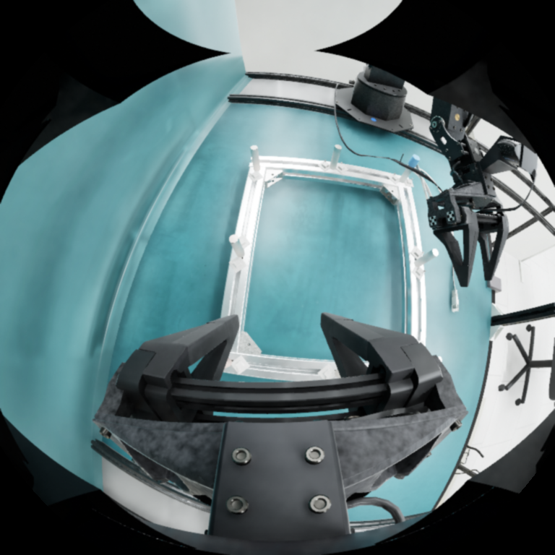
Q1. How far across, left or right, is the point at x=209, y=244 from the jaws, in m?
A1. It's 0.110 m left.

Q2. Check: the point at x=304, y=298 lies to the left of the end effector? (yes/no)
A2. no

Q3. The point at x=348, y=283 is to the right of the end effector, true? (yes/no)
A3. yes

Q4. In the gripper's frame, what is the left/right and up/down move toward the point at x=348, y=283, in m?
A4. The gripper should go 0.109 m right and 0.050 m down.

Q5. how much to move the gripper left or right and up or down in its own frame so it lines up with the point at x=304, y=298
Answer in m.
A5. The in-plane displacement from the gripper axis to the point at x=304, y=298 amounts to 0.040 m right and 0.069 m down.

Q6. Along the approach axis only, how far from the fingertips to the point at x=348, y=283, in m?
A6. Estimated 0.162 m.

